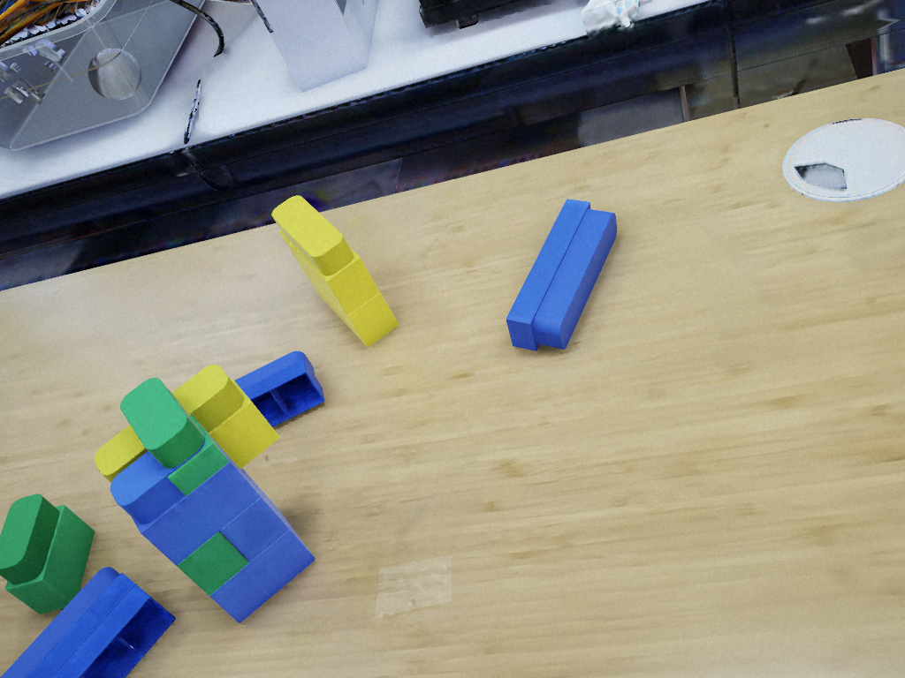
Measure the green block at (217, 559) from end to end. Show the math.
Real size ≈ 3.1 cm
Edges: (193, 580), (234, 546)
Size in pixels = √((234 - 193)² + (580 - 546)²) = 53 px
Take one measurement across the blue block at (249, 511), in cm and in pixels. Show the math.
Real size ≈ 3.4 cm
Edges: (223, 533), (265, 498)
Size in pixels = √((265 - 223)² + (533 - 498)²) = 55 px
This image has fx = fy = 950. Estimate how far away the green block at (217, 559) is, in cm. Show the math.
Depth = focal length · real size / size in pixels = 950 · 3.1 / 53 = 55.6 cm
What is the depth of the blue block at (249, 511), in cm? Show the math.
Depth = focal length · real size / size in pixels = 950 · 3.4 / 55 = 58.7 cm
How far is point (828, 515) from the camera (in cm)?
52.2
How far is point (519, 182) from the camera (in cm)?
82.7
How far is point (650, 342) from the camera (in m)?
0.652
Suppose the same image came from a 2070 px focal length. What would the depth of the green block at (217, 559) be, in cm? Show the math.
Depth = focal length · real size / size in pixels = 2070 · 3.1 / 53 = 121.1 cm
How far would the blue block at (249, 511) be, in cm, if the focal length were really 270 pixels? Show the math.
Depth = focal length · real size / size in pixels = 270 · 3.4 / 55 = 16.7 cm
